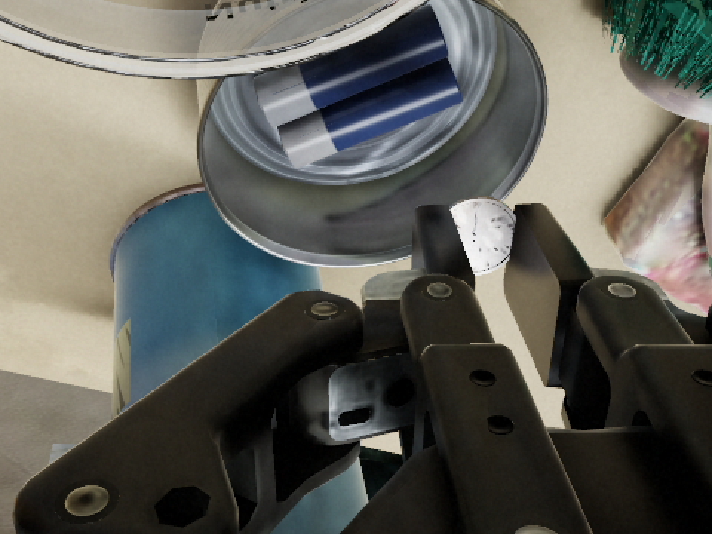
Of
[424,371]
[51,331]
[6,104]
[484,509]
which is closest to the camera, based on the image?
[484,509]

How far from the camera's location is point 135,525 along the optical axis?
0.08m

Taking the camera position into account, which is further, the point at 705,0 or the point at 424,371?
the point at 705,0

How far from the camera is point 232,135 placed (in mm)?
227

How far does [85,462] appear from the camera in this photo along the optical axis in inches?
3.48

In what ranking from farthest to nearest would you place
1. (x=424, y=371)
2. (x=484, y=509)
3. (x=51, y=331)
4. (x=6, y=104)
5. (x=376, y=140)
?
1. (x=51, y=331)
2. (x=376, y=140)
3. (x=6, y=104)
4. (x=424, y=371)
5. (x=484, y=509)

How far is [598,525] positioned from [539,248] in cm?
7.1

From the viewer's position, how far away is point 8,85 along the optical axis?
203mm

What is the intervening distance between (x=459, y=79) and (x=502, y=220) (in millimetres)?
73

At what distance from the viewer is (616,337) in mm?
115

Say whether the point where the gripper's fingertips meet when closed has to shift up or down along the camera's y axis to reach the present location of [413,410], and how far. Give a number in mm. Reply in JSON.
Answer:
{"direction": "down", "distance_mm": 27}

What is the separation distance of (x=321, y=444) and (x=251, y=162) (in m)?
0.13

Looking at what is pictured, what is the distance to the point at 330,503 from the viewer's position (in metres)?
0.18

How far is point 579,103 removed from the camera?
0.24m

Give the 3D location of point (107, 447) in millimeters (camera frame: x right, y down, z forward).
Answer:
(-28, 21, 91)

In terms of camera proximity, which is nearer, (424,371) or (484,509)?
(484,509)

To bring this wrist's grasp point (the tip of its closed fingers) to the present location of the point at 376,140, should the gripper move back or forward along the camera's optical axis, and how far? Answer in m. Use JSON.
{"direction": "forward", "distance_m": 0.065}

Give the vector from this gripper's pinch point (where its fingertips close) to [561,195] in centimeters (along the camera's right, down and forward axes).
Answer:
(4.4, -2.0, 10.2)

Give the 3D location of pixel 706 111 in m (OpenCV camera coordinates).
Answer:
(0.083, -0.037, 0.192)

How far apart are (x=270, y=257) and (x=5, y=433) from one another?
1898mm

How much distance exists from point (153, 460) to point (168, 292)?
13.0cm

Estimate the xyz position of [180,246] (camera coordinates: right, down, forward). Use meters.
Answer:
(-0.050, -0.006, 0.225)

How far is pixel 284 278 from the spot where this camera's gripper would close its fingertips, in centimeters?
7.1

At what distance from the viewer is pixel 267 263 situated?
22.5 cm

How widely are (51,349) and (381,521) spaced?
226mm

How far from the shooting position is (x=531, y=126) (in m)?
0.21

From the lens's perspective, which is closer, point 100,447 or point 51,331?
point 100,447
